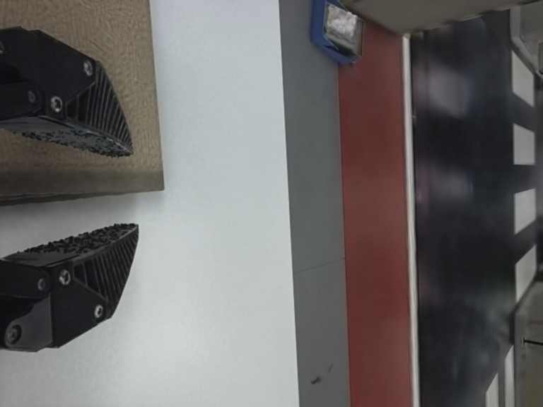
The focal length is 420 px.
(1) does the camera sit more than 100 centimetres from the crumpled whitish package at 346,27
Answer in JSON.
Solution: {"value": true}
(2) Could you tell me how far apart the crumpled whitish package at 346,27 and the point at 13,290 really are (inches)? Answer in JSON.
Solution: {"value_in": 76.3}
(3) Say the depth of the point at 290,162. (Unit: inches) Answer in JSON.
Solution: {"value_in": 66.5}
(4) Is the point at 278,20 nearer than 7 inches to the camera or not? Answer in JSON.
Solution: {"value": false}
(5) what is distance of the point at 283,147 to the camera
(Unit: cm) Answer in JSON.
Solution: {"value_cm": 34.5}
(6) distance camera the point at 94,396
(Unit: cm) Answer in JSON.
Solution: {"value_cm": 22.0}
